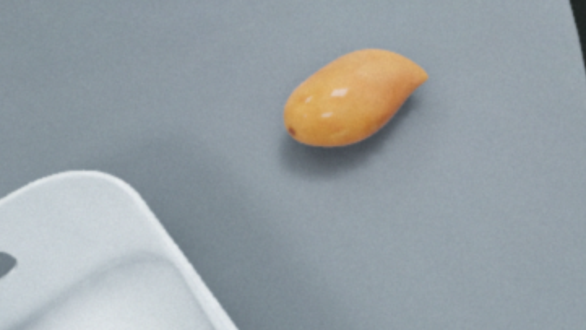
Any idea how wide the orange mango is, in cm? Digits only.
6.2
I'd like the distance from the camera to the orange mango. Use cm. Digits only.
29.3
